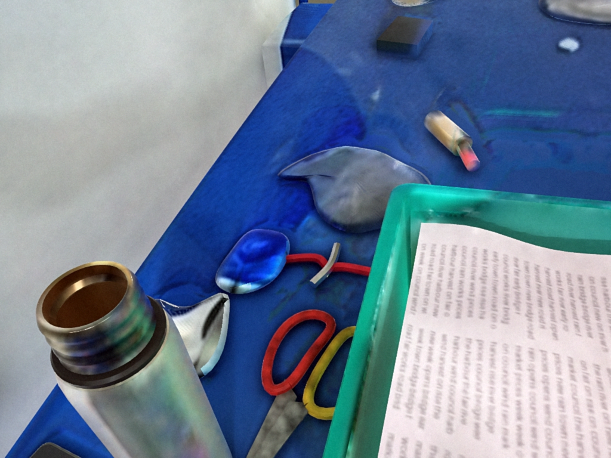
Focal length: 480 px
| less depth (the silver bottle @ (111, 336) vs the bent red rod @ (343, 267)) | The silver bottle. |
| range the small dark box @ (404, 40) to the bent red rod @ (343, 267) | 61.6 centimetres. |
| d(the grey pouch @ (359, 202), the silver bottle @ (111, 336)) | 40.9 centimetres. |
